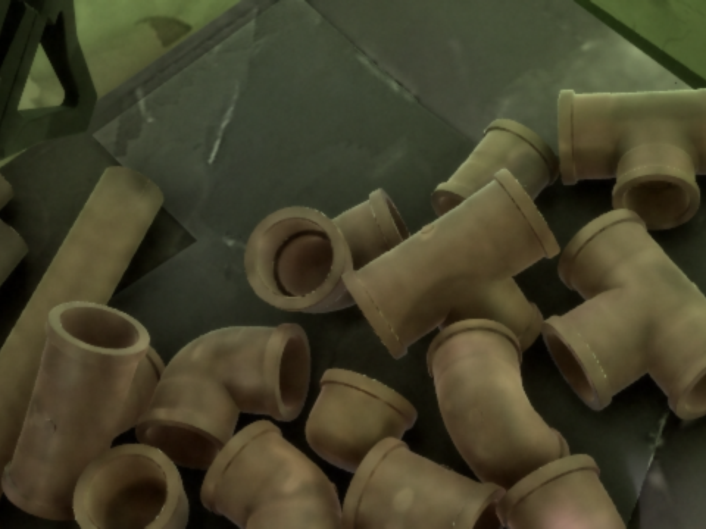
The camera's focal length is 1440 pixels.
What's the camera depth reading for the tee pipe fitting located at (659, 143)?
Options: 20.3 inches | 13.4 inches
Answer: 20.3 inches
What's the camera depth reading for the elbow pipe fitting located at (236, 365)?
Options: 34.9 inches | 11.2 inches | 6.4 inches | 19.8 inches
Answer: 19.8 inches
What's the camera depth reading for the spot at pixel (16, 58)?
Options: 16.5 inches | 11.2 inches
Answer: 16.5 inches
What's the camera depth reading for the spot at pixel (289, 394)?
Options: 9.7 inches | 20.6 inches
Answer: 20.6 inches
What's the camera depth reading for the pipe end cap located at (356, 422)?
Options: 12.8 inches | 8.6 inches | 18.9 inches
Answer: 18.9 inches
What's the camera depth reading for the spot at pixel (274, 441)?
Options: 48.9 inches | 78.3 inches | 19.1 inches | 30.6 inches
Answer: 19.1 inches
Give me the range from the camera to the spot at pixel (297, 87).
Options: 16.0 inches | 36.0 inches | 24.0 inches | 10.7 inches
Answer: 24.0 inches
